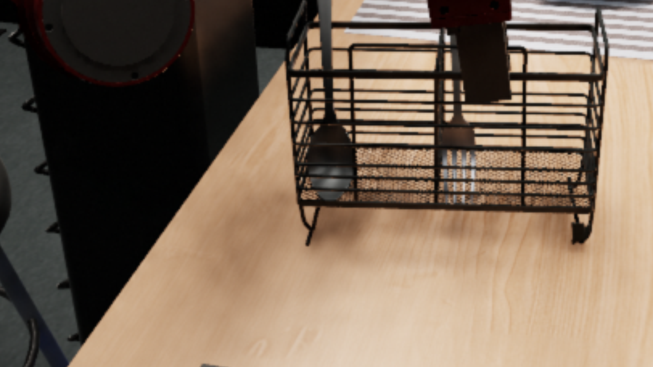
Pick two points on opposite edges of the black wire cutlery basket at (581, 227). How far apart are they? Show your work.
Real size ≈ 20.6 cm
Opposite edges: (289, 122), (601, 131)
Size in pixels = √((601 − 289)² + (131 − 122)²) = 312 px
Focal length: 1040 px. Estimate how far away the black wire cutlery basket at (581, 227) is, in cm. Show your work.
Distance = focal length × real size / size in pixels = 1040 × 20.6 / 312 = 68.7 cm
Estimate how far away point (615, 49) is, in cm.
97.2
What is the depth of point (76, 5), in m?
0.512
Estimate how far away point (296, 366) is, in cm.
60.2
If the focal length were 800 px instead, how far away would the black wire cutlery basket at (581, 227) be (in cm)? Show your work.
Distance = focal length × real size / size in pixels = 800 × 20.6 / 312 = 52.8 cm
